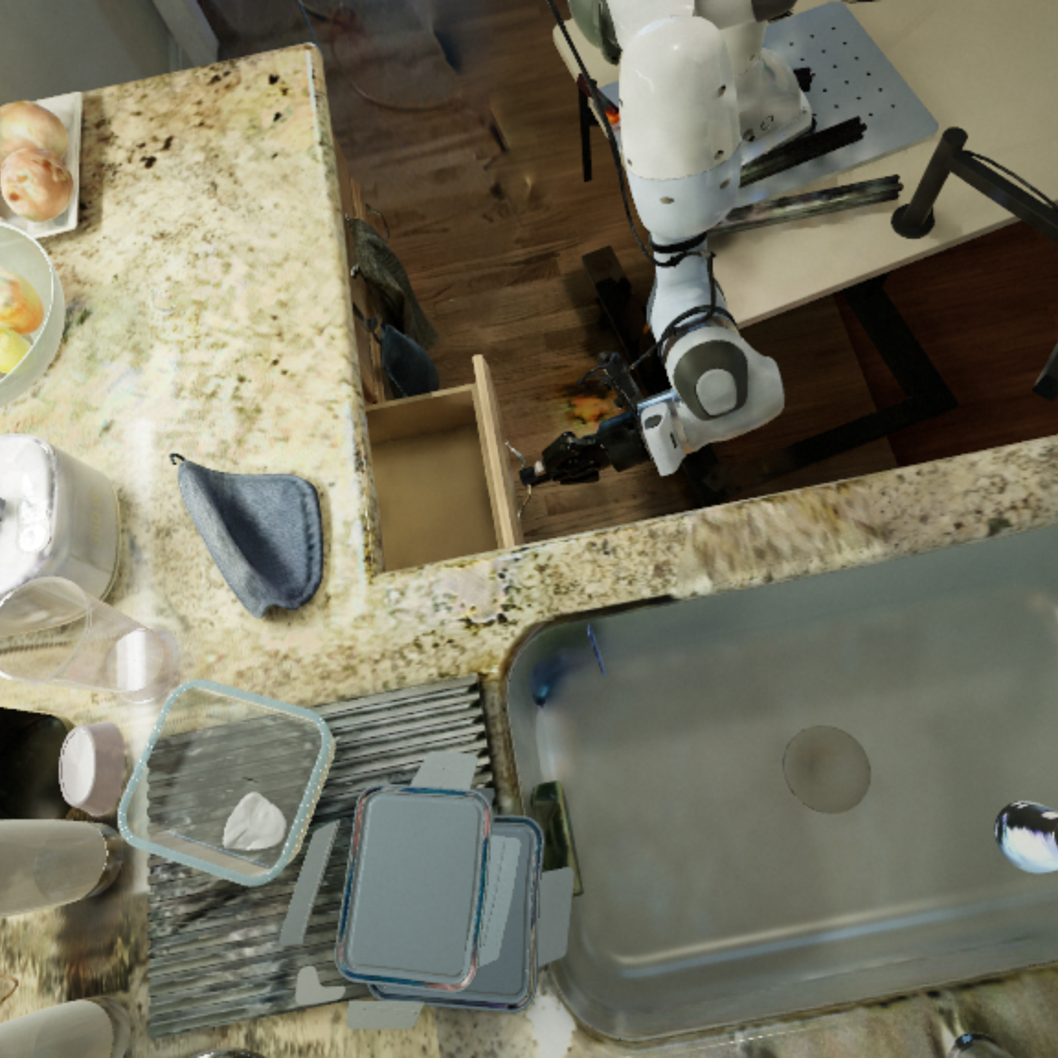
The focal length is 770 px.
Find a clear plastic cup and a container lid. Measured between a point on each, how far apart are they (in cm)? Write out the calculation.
Clear plastic cup: at (98, 634), depth ≈ 74.6 cm
Container lid: at (432, 866), depth ≈ 77.2 cm
Gap across the image ≈ 39.5 cm
Depth gap = 77.2 - 74.6 = 2.6 cm
Total distance = sqrt(gap across the image^2 + depth gap^2) = sqrt(39.5^2 + 2.6^2) = 39.6 cm
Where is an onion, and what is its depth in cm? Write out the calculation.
Pixel: (41, 173)
Edge pixels: (36, 149), (36, 222)
Size in the image = 222 - 149 = 73 px
Physical size ≈ 9.6 cm
Distance from the camera = focal length * physical size / size in the image = 770 * 9.6 / 73 = 101.3 cm
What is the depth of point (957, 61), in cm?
125.3
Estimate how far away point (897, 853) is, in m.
0.973
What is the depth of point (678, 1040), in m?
0.735
